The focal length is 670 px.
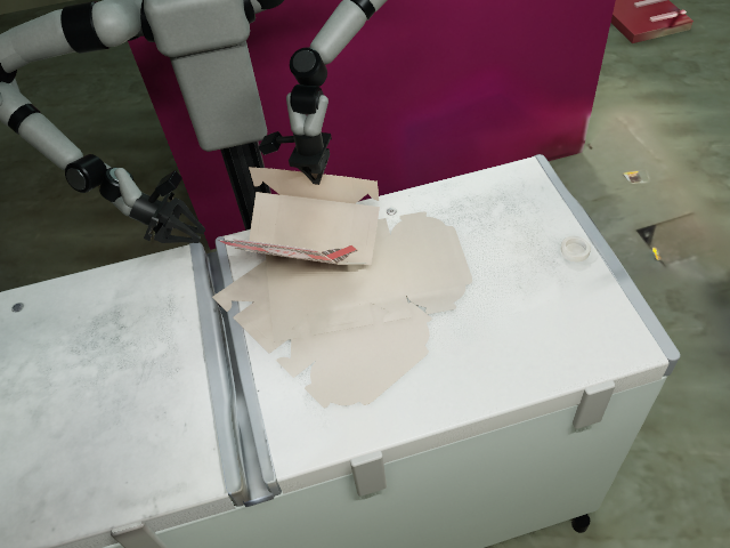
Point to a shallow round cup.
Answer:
(569, 244)

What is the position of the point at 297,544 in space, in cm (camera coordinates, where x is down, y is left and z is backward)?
(58.2, 14.6, -144.1)

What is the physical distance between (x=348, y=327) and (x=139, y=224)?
5.812 ft

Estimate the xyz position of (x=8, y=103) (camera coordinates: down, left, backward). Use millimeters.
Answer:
(-334, 698, -1308)

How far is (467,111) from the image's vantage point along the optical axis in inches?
101.03

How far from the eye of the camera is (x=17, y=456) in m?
1.259

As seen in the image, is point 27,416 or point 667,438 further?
point 667,438

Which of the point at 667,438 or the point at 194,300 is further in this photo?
the point at 667,438

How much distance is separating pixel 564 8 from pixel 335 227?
1.409 metres

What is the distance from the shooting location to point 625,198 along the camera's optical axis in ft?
8.941

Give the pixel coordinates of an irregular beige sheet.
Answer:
(428,255)

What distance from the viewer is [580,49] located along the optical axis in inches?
98.39

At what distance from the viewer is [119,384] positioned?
1.343 m

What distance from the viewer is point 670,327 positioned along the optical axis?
231.8cm

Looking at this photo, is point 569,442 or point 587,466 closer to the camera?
point 569,442

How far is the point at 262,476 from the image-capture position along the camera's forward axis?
119.4cm

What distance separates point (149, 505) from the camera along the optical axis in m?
1.178

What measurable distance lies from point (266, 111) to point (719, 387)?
1760 mm

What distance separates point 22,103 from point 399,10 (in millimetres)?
1276
